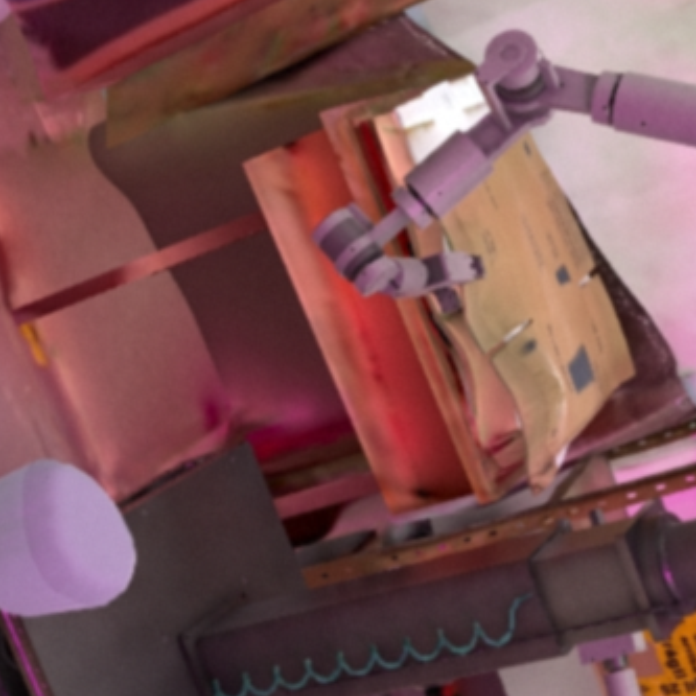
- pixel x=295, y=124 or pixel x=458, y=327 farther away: Pixel x=295, y=124.
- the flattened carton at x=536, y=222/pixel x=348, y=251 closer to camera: Pixel x=348, y=251.
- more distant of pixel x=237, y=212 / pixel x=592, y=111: Pixel x=237, y=212.
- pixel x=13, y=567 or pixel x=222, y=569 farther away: Pixel x=222, y=569.
